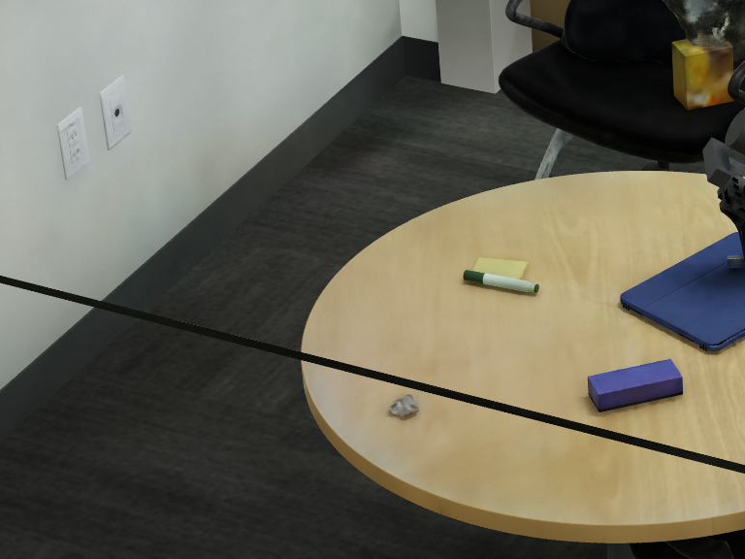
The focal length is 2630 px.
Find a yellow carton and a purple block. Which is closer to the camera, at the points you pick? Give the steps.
Yellow carton: pixel (695, 64), depth: about 477.5 cm
Purple block: pixel (666, 382), depth: about 360.3 cm
Compare the depths: 360.3 < 477.5
Closer: purple block
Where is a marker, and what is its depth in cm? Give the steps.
Location: (476, 275)
Opposite edges: (463, 274), (539, 288)
Size in the image = sqrt((539 - 463)^2 + (288 - 274)^2) = 77 px
Physical size: about 11.9 cm
Depth = focal length * physical size / size in the image = 2630 * 11.9 / 77 = 406.5 cm
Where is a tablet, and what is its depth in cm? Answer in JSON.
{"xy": [706, 292], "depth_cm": 381.0}
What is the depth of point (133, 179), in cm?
513.3
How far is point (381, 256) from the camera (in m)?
4.00
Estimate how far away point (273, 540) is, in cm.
459.9
